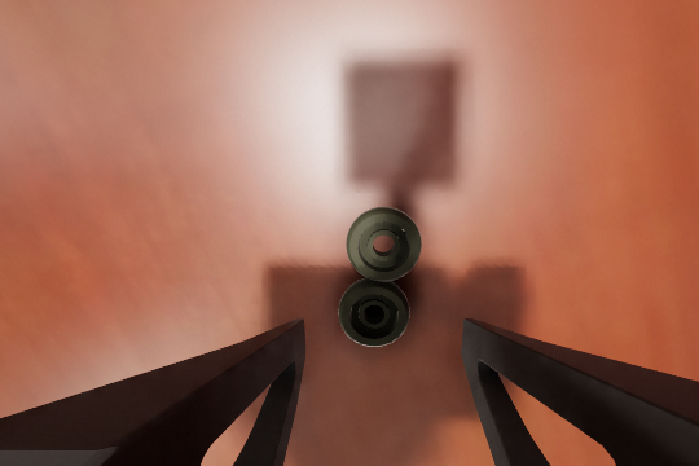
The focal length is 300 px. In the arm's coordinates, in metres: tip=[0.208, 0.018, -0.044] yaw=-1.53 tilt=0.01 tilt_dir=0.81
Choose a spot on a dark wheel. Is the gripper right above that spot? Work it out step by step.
Dark wheel: pixel (351, 304)
Where the gripper would land: (381, 305)
Offset right in the image ≈ -0.012 m
Offset up in the image ≈ 0.004 m
Image right, in the arm's axes = (cos(yaw), sin(yaw)) = (cos(-1.53), sin(-1.53)) = (0.041, -0.999)
Image up, in the arm's axes = (-sin(yaw), cos(yaw)) = (0.999, 0.041)
Move = offset right · image right + offset up · image up = -0.012 · (0.041, -0.999) + 0.004 · (0.999, 0.041) = (0.004, 0.012) m
Goal = tip + move = (0.208, 0.018) + (0.004, 0.012) = (0.212, 0.030) m
Length of the move = √(0.004² + 0.012²) = 0.013 m
Lined up (within 0.02 m)? 0.013 < 0.02, so yes
